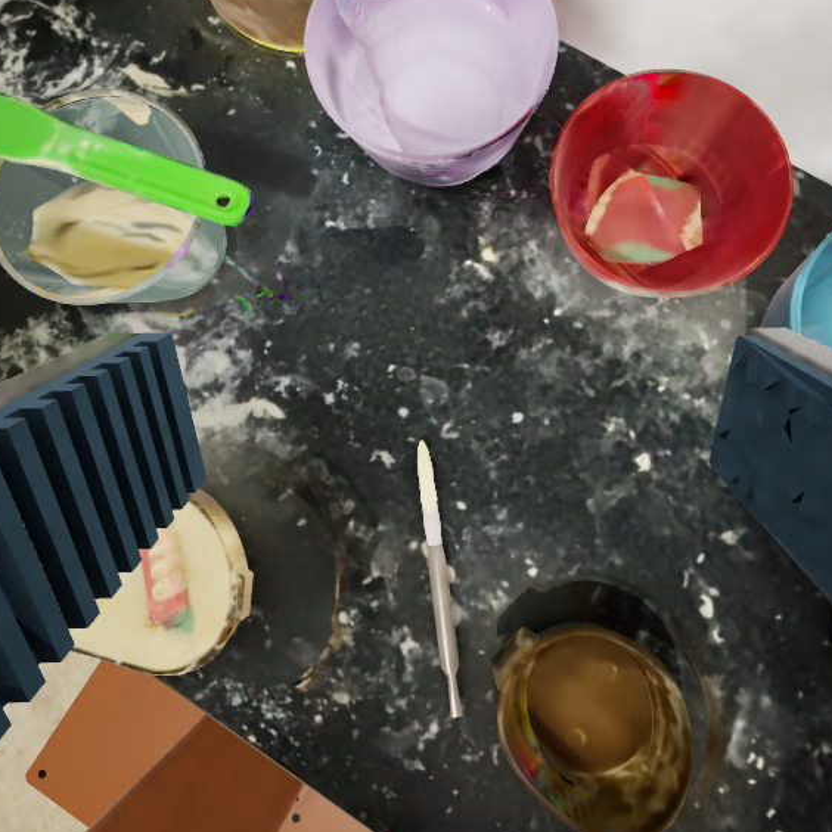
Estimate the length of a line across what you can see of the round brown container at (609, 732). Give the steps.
Physical size ≈ 8.3 cm
Edge pixels: (501, 744), (690, 726)
Apparent size = √((690 − 501)² + (744 − 726)²) = 190 px
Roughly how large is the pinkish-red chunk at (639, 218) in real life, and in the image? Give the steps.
Physical size ≈ 5.4 cm
Edge pixels: (588, 218), (700, 218)
Apparent size = 700 − 588 = 112 px
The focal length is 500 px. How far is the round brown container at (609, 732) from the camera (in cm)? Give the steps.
Distance from the camera = focal length × physical size / apparent size = 500 × 8.3 / 190 = 21.8 cm
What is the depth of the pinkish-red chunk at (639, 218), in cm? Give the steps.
Distance from the camera = focal length × physical size / apparent size = 500 × 5.4 / 112 = 24.1 cm
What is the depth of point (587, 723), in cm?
23.7
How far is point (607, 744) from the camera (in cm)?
23.5
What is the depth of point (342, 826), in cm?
72.0
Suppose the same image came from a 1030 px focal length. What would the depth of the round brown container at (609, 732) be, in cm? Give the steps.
Distance from the camera = focal length × physical size / apparent size = 1030 × 8.3 / 190 = 45.0 cm
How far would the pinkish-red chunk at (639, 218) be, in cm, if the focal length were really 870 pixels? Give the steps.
Distance from the camera = focal length × physical size / apparent size = 870 × 5.4 / 112 = 41.9 cm
